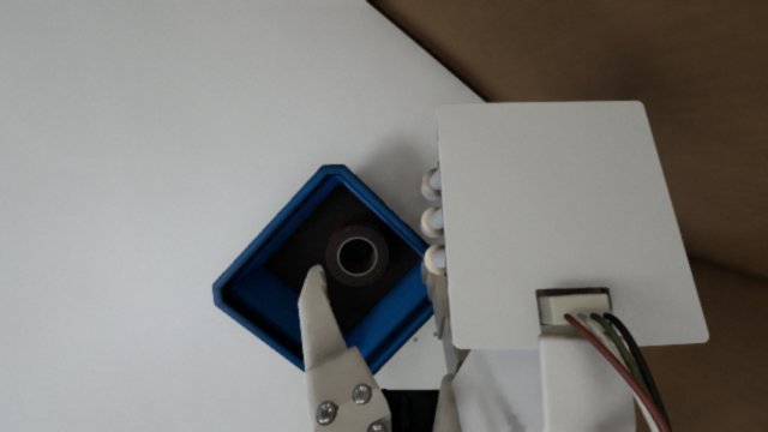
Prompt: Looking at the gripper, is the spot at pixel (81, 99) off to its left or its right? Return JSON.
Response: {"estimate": "left"}

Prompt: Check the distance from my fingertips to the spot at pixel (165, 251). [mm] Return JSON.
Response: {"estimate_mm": 179}

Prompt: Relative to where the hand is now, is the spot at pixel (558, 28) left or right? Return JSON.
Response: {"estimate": "right"}

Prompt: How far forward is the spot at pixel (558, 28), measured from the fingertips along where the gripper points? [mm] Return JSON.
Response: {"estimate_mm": 33}

